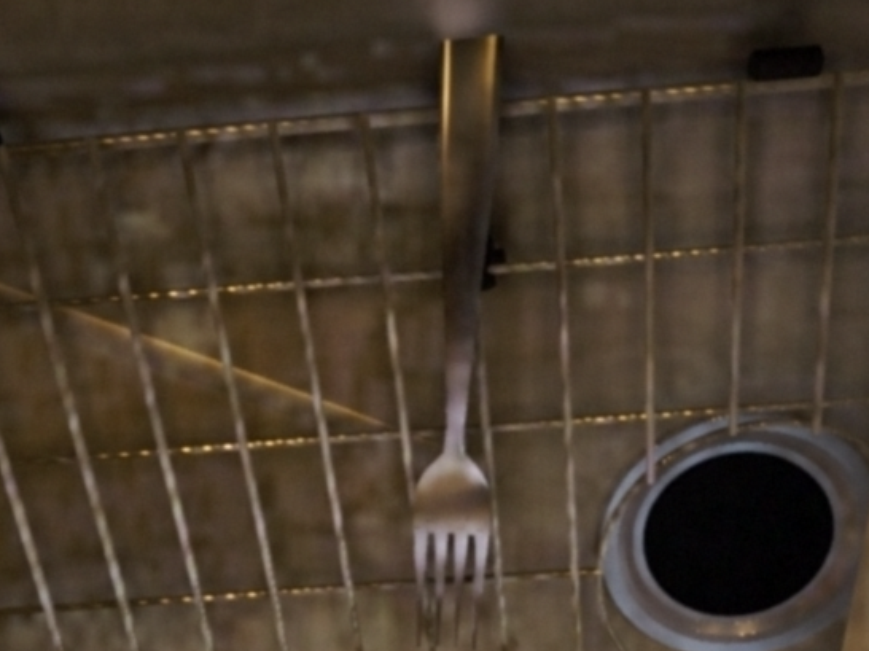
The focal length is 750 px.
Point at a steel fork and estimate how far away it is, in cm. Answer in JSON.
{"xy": [467, 179], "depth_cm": 21.8}
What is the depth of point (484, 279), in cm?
23.4
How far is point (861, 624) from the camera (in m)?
0.242
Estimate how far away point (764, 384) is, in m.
0.275
